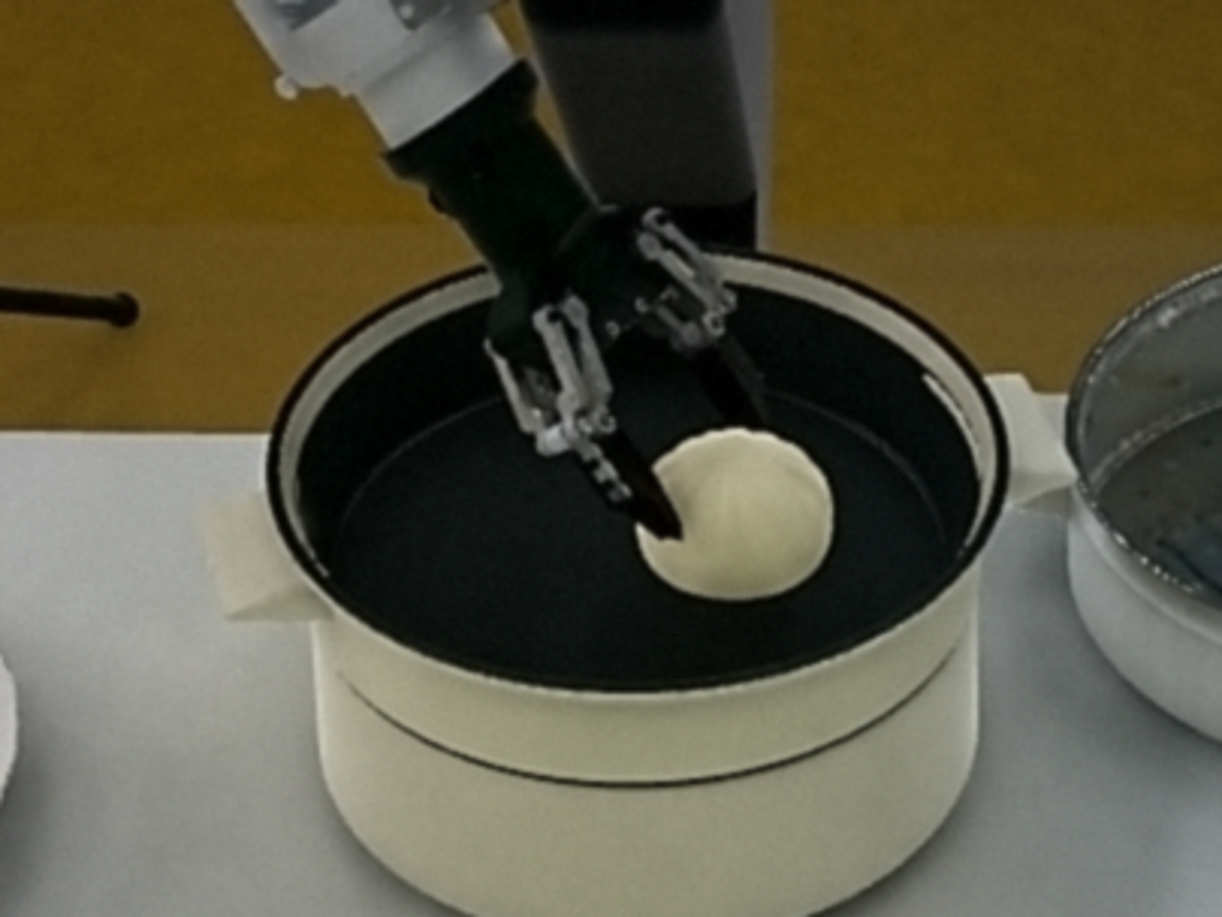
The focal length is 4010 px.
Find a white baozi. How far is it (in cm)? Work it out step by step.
Location: (758, 493)
Edges: (719, 596), (755, 434)
Span in pixels = sqrt((755 - 719)^2 + (596 - 434)^2) = 166 px
True span ≈ 6.6 cm
Depth = focal length * true span / span in pixels = 4010 * 6.6 / 166 = 159.4 cm
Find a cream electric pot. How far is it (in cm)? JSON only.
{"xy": [710, 891], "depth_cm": 159.1}
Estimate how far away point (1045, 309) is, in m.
3.241
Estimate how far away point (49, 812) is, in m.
1.696
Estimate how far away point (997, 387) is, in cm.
167.6
